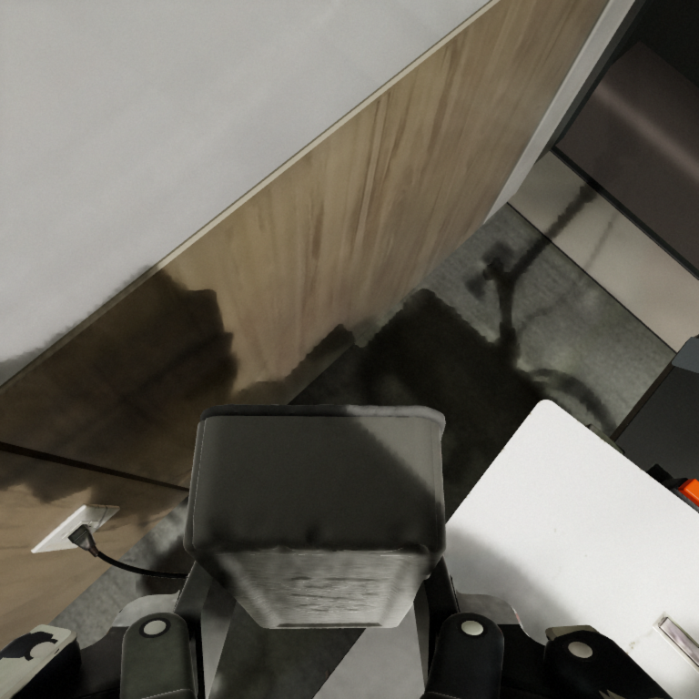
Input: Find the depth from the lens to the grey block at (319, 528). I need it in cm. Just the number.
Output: 10.8
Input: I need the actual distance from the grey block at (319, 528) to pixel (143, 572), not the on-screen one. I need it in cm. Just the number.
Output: 78.6
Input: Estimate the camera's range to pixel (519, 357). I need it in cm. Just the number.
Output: 140.3
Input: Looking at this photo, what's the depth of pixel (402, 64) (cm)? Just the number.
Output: 50.9
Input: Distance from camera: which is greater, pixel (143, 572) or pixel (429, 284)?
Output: pixel (429, 284)
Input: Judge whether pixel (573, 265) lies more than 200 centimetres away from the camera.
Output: no
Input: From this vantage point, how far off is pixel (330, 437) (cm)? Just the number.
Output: 11.6
